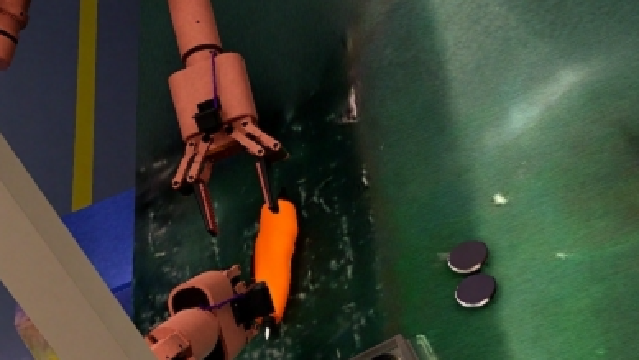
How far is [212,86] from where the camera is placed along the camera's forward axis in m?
1.75

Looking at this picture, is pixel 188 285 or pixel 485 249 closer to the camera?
pixel 188 285

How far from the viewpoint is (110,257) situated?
2.43 meters

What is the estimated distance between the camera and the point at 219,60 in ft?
5.77

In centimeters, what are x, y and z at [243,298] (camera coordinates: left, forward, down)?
(7.4, 153.1, 11.6)

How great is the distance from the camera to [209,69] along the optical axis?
175.8 centimetres

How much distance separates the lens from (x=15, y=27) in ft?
6.35

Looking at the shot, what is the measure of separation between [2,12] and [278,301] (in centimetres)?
50.9

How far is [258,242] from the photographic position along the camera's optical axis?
1833 millimetres

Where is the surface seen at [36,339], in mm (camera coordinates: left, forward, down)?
(438, 2415, 247)

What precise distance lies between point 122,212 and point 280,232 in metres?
0.72

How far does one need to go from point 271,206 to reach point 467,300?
231 mm

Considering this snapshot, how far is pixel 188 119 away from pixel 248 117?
0.228ft

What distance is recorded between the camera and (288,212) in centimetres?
185.5

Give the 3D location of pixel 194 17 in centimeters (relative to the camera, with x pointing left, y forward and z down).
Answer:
(14.2, 178.9, -18.5)

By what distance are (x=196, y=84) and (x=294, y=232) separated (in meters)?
0.22

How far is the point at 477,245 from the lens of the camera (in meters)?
1.73

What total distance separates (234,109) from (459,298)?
0.32m

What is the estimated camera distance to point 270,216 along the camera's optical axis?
1.85 m
